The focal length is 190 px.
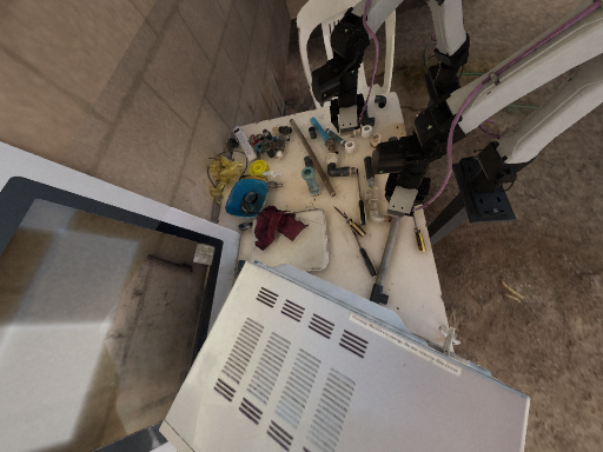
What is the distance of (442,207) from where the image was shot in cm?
129.4

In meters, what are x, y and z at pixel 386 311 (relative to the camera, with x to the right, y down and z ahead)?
(0.157, 0.157, 0.356)

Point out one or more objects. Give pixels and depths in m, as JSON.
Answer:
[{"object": "blue bowl", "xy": [247, 185], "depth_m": 0.808}, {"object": "maroon rag", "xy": [277, 217], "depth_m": 0.641}, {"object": "flat off-white panel", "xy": [309, 248], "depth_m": 0.633}, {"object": "teal coupling", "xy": [305, 173], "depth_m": 0.660}, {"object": "long grey pipe", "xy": [375, 293], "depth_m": 0.541}, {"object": "white power strip", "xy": [240, 134], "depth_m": 0.939}]

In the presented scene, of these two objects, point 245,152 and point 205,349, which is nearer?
point 205,349

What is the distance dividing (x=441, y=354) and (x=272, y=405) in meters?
0.269

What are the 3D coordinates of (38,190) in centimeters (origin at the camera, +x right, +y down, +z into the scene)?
(-48.7, -6.6, 35.7)

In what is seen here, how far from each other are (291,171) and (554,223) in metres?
1.509

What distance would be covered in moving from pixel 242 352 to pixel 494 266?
1.424m

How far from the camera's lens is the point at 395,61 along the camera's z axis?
1.766 meters

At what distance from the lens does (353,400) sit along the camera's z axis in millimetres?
286

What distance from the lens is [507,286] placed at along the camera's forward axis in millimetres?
1056

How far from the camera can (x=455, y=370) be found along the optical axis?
271 millimetres

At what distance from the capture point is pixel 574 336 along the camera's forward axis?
0.927 m

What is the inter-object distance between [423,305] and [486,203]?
33.8 centimetres

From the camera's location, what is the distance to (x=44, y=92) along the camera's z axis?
395mm

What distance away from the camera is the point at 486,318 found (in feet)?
3.422

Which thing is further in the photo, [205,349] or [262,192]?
[262,192]

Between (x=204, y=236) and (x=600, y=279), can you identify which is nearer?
(x=204, y=236)
